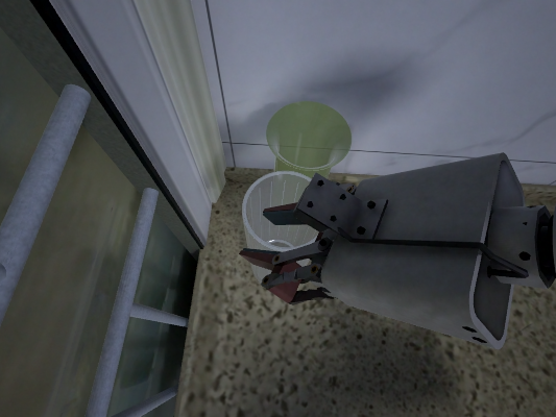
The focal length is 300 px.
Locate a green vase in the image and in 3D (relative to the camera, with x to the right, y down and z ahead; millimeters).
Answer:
(291, 141), at (19, -93, 412)

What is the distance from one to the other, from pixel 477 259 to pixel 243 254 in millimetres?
192

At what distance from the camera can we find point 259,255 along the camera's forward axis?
254 millimetres

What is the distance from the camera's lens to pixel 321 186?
178 mm

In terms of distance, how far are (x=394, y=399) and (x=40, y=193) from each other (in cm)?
51.0

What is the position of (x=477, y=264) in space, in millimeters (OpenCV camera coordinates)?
(79, 22, 119)

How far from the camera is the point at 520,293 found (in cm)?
51.8

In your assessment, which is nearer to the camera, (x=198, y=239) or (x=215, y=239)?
(x=198, y=239)

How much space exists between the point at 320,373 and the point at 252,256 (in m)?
0.299

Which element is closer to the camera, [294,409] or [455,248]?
[455,248]

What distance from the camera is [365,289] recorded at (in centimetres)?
15.1

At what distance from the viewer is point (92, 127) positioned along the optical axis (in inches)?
9.29

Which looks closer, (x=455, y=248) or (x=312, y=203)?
(x=455, y=248)

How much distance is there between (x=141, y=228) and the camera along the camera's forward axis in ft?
1.013

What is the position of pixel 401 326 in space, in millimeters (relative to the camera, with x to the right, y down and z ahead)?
(201, 194, 487)

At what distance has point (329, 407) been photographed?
17.17 inches

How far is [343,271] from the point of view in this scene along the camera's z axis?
0.164 meters

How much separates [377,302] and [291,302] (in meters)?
0.087
